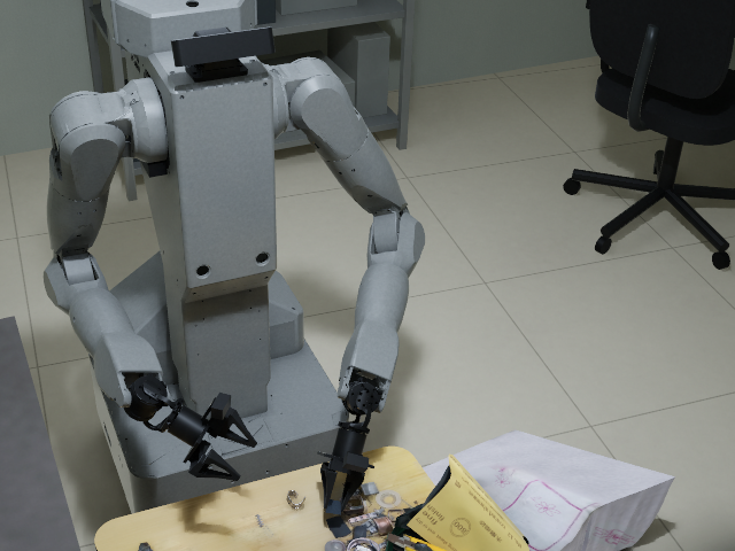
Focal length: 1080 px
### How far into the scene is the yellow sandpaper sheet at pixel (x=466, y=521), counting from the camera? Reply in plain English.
The yellow sandpaper sheet at pixel (x=466, y=521) sits 6.6 feet from the camera.

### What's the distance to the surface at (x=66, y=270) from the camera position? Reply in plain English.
The distance between the lens and the surface at (x=66, y=270) is 7.3 feet.

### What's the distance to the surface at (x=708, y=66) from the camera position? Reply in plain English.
The surface at (x=708, y=66) appears at a camera distance of 9.8 feet.

